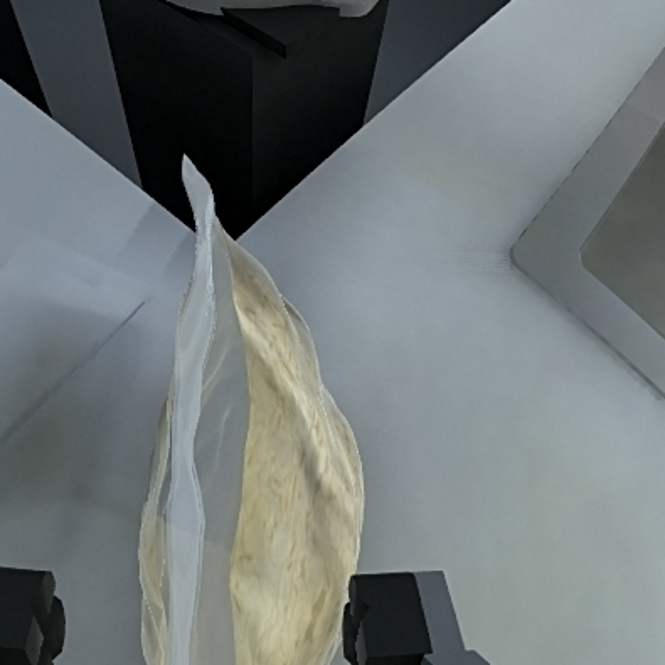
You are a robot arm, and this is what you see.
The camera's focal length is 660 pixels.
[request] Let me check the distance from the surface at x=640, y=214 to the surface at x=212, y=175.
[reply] Estimated: 15.1 inches.
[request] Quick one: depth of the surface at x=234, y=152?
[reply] About 16.8 inches from the camera.
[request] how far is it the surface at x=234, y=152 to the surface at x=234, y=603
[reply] Roughly 13.9 inches in a straight line.
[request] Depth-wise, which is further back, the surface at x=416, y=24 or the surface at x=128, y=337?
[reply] Probably the surface at x=416, y=24.
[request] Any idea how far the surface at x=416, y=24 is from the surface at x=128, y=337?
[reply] Looks like 57.9 inches.
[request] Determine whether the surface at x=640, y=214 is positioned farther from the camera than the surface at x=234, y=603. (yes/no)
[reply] Yes.
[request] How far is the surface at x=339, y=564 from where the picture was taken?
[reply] 6.3 inches from the camera.
